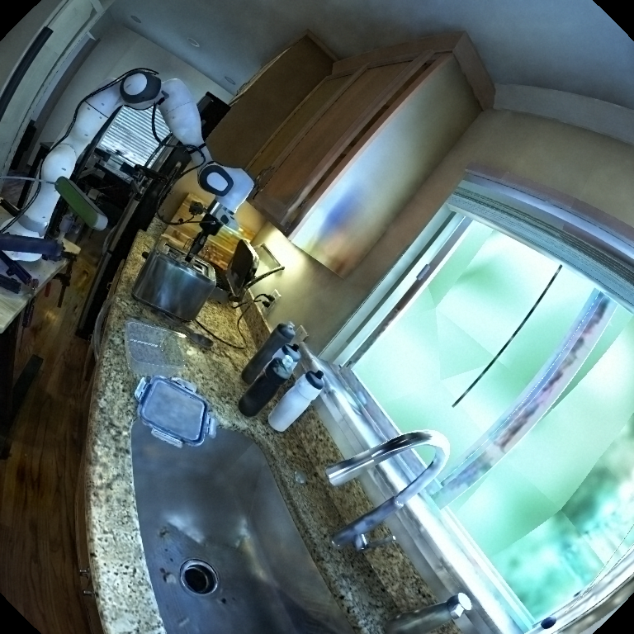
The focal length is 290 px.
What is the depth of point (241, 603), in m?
0.461
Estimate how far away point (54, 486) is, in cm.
73.7
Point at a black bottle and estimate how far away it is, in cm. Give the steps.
Pixel: (246, 405)
Opposite edges: (251, 384), (270, 401)
Apparent size = √((270 - 251)² + (401 - 384)²) = 25 px
Real size ≈ 7.2 cm
Depth = focal length · real size / apparent size = 290 · 7.2 / 25 = 83.5 cm
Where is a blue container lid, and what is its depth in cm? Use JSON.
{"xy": [172, 421], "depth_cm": 59.2}
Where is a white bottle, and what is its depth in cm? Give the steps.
Pixel: (284, 419)
Opposite edges: (283, 396), (302, 412)
Apparent size = √((302 - 283)² + (412 - 396)²) = 25 px
Real size ≈ 7.4 cm
Depth = focal length · real size / apparent size = 290 · 7.4 / 25 = 85.8 cm
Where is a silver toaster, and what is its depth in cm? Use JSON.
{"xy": [174, 295], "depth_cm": 89.8}
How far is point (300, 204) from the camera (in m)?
0.846
